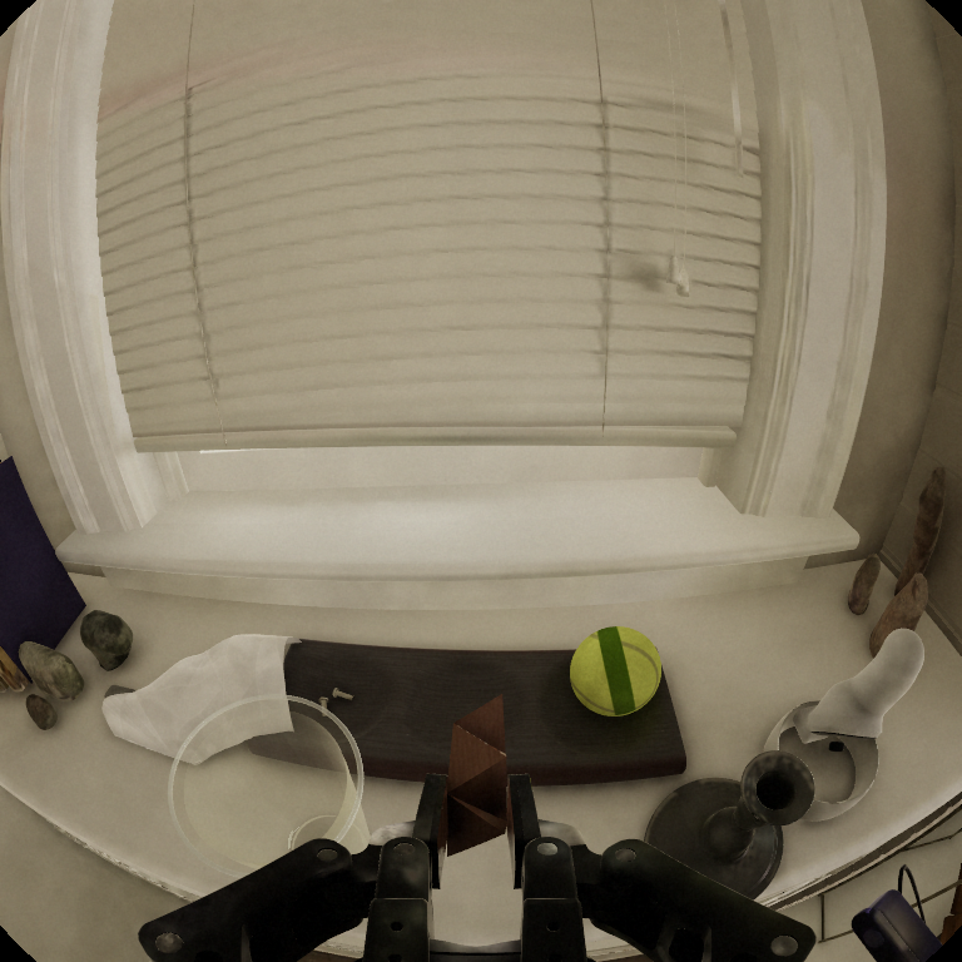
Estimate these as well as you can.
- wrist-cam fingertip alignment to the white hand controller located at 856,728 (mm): 235 to the right, then 43 down
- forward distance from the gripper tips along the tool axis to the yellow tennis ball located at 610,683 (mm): 130
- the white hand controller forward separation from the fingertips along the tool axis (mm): 57
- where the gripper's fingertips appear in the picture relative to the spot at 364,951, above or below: above
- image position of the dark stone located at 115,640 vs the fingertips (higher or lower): higher
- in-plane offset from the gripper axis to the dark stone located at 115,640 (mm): 334 to the left, then 26 down
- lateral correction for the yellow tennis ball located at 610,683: right
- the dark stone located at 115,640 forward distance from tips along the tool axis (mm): 175
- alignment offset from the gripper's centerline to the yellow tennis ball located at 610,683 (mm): 83 to the right, then 10 down
